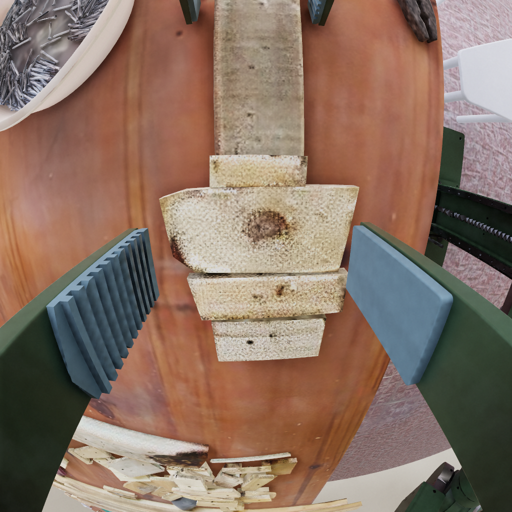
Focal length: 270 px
Q: Check whether the width of the large wooden block near (285, 245) is under 20mm. Return a boolean.
A: false
Q: Determine the length of the small thin wooden block near (288, 171). Use mm. Just the number.
A: 49
Q: What's the physical length of the large wooden block near (285, 245)? Use mm. Just the number.
A: 100
Q: How far away does the large wooden block near (285, 245) sit from the point where this was shot? Use mm. Just the number.
A: 142
